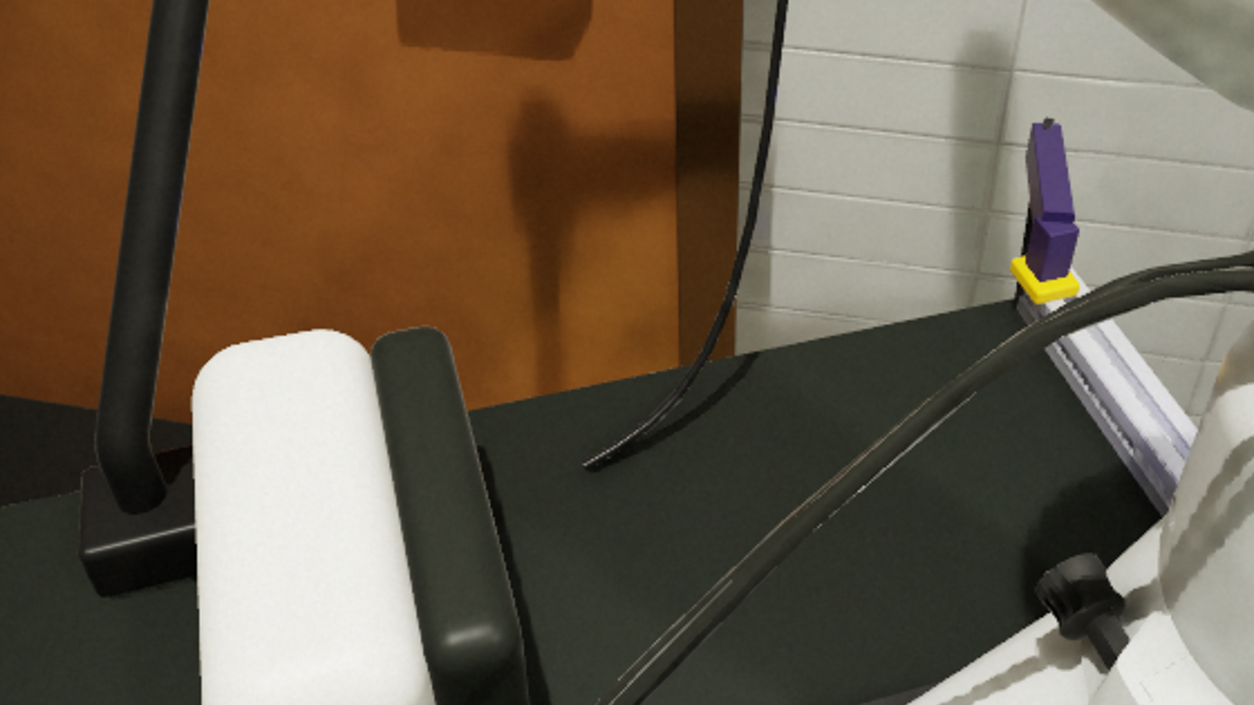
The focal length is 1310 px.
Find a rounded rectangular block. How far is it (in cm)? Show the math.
Pixel: (377, 493)
Edge pixels: (199, 596), (503, 561)
Size in the image = √((503 − 199)² + (596 − 561)²) = 306 px
Real size ≈ 9.7 cm
Depth = focal length × real size ÷ size in the image = 1310 × 9.7 ÷ 306 = 41.5 cm
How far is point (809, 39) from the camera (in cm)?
109.2
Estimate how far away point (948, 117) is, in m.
1.12
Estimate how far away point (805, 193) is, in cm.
119.9
